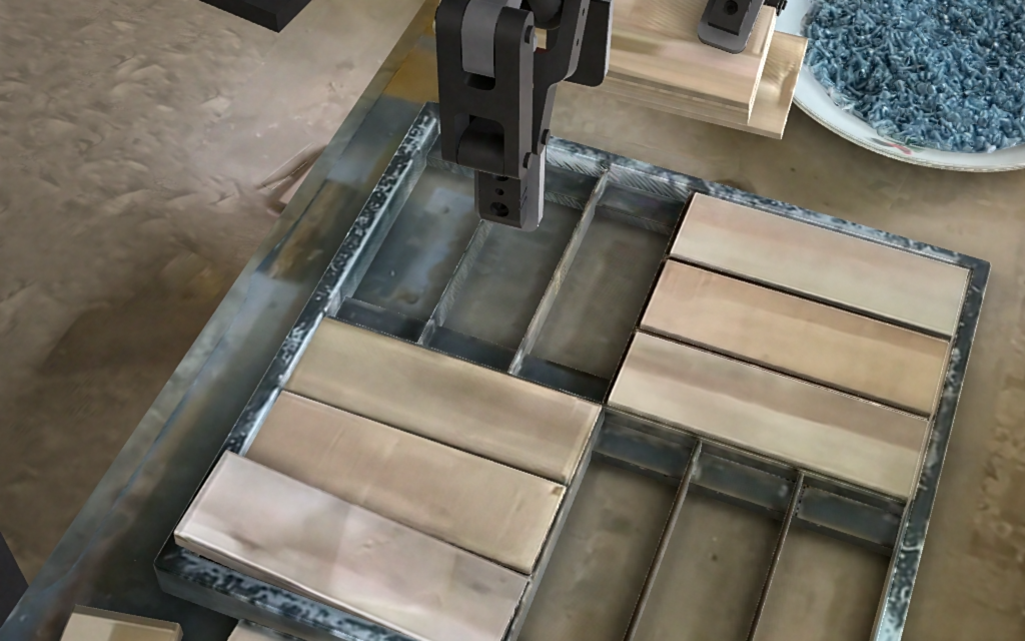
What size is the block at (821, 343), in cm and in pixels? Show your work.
Actual size ≈ 14.4 cm
Endpoints: (654, 290), (939, 381)
Apparent size = √((939 − 654)² + (381 − 290)²) = 299 px
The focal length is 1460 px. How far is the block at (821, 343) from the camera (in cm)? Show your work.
Distance from the camera = focal length × actual size ÷ apparent size = 1460 × 14.4 ÷ 299 = 70.3 cm
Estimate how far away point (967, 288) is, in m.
0.737
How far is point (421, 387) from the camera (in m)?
0.693
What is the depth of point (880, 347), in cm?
71.1
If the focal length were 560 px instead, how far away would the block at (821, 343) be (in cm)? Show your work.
Distance from the camera = focal length × actual size ÷ apparent size = 560 × 14.4 ÷ 299 = 27.0 cm
